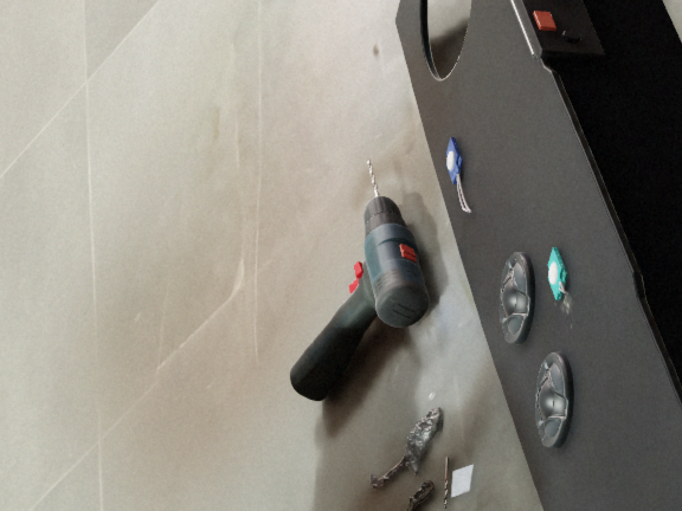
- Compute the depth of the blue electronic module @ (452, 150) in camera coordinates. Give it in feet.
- 11.0 ft
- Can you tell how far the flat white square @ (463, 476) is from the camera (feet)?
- 10.5 ft
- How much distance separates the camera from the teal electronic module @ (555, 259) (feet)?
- 10.0 ft
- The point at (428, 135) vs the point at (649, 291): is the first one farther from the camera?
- yes
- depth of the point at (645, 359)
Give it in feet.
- 9.2 ft
